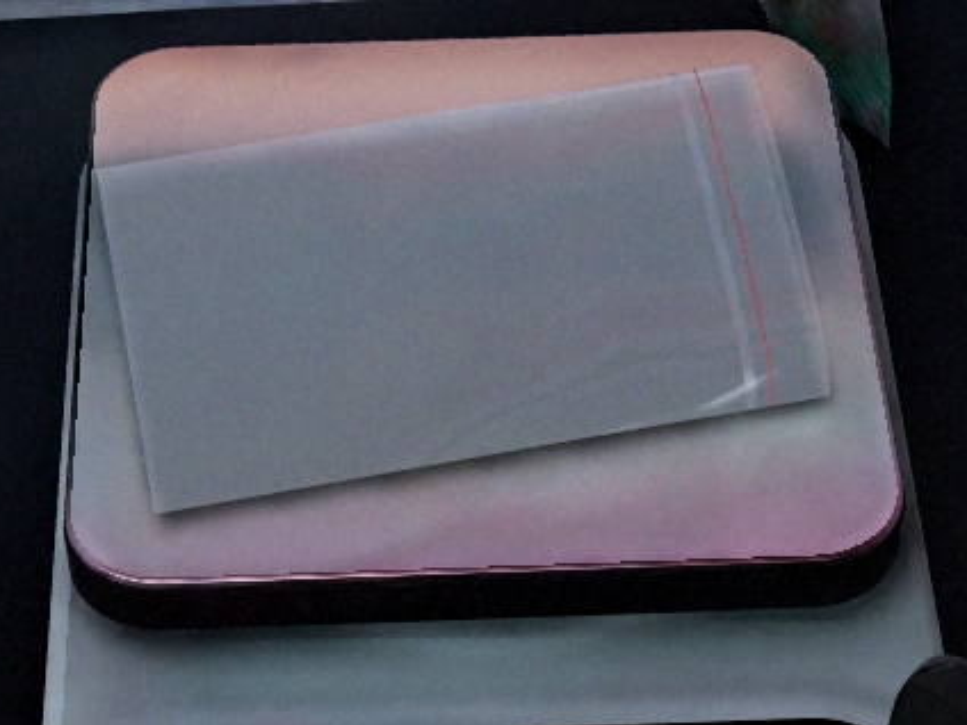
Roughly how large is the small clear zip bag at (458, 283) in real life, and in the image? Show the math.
Actual span ≈ 10.9 cm
Edges: (123, 342), (797, 225)
Apparent span = sqrt((797 - 123)^2 + (342 - 225)^2) = 684 px
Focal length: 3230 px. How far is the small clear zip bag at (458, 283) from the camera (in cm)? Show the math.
Depth = focal length * actual span / apparent span = 3230 * 10.9 / 684 = 51.5 cm
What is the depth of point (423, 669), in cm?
48.6
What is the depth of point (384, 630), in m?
0.49
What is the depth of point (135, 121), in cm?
54.7
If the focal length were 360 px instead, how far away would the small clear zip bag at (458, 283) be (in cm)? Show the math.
Depth = focal length * actual span / apparent span = 360 * 10.9 / 684 = 5.7 cm
